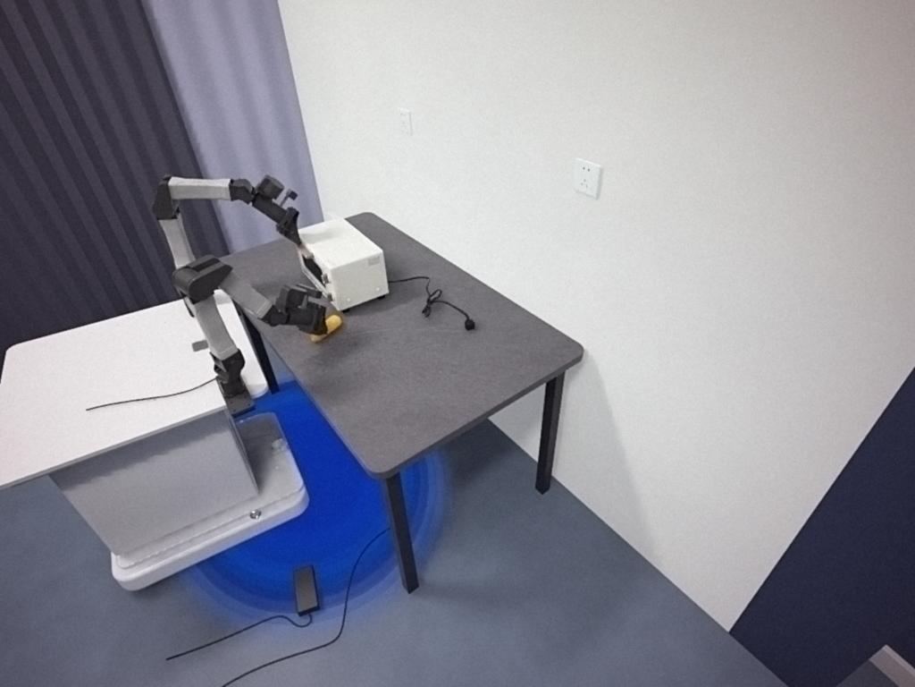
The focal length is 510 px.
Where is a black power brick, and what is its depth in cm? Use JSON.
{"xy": [304, 599], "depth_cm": 175.1}
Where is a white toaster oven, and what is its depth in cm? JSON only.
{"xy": [351, 262], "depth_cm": 173.0}
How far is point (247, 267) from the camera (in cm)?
212.5
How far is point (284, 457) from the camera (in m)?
2.115
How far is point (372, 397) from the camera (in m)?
1.492
